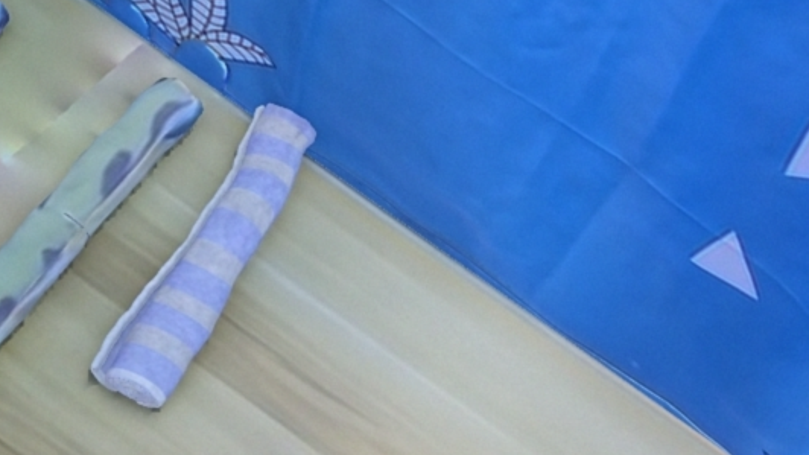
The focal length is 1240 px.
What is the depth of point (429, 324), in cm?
96.4
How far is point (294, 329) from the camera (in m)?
0.931
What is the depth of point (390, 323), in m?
0.956
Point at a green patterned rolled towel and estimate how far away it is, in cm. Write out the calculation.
Position in the image: (117, 163)
Endpoints: (36, 207), (82, 247)
Apparent size = √((82 - 36)² + (247 - 207)²) = 61 px
Real size ≈ 4.4 cm
Depth = focal length × real size / apparent size = 1240 × 4.4 / 61 = 89.4 cm
